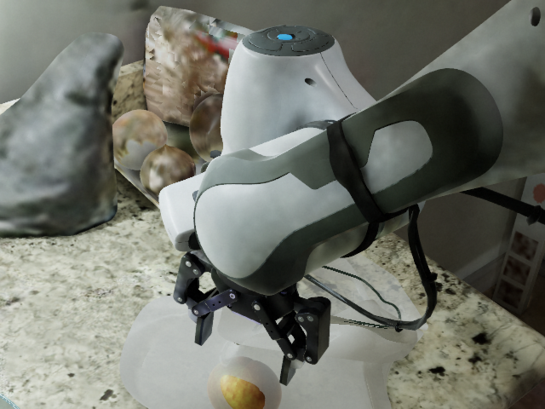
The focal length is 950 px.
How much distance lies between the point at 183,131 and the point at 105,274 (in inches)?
12.74

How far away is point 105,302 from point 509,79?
0.680m

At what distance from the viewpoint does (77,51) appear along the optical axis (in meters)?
1.088

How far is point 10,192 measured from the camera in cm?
111.3

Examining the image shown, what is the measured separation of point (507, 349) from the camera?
106.3cm

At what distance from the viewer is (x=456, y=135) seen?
0.494 metres

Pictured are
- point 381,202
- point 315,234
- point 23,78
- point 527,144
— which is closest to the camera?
point 527,144

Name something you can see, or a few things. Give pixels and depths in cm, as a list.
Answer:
- yellow-orange fruit (245, 393): 90.2 cm

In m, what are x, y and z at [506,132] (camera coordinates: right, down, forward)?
(0.121, -0.037, 0.490)

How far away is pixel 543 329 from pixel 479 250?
0.269 meters

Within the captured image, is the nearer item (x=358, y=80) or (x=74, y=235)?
(x=74, y=235)

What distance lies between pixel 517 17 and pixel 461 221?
72.14 inches

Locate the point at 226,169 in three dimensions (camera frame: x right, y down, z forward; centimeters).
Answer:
(-3.0, -2.3, 62.3)

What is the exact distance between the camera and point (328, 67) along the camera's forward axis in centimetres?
68.6

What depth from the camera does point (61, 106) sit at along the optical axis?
3.602 feet

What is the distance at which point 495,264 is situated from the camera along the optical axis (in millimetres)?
2533

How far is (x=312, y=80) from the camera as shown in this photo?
26.89 inches
